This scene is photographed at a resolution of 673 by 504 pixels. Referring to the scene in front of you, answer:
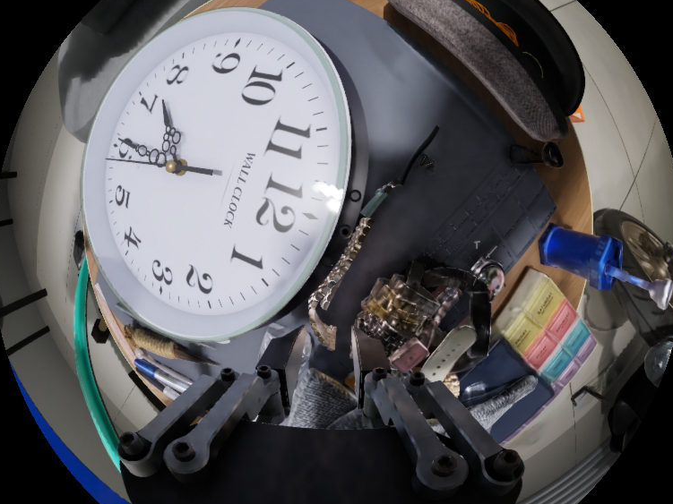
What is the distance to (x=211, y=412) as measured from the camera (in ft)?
0.146

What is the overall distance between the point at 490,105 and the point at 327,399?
23.4 centimetres

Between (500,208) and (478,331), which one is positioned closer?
(478,331)

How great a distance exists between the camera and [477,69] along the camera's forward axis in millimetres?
89

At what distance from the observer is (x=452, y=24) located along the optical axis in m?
0.076

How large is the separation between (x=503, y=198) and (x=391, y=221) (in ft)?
0.288

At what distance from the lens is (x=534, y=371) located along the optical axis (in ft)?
0.441

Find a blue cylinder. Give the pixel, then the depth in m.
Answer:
(563,243), 0.120 m

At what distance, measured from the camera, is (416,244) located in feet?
0.504

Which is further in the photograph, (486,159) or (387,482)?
(486,159)

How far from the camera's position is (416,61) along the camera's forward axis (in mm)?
125

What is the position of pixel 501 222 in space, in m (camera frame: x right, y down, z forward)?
(0.121, -0.022, 0.146)

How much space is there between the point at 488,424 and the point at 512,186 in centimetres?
17.9

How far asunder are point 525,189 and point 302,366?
0.213m

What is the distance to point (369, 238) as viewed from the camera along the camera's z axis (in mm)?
155

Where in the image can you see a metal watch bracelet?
(329,333)

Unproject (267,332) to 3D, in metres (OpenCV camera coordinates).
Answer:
(-0.052, 0.060, 0.167)

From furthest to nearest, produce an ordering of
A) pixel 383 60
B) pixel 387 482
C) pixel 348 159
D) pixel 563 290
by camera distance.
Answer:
pixel 563 290 > pixel 383 60 > pixel 348 159 > pixel 387 482

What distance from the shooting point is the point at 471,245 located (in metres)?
0.152

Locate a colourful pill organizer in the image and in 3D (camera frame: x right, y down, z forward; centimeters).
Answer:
(555,321), at (17.4, 5.6, 12.8)
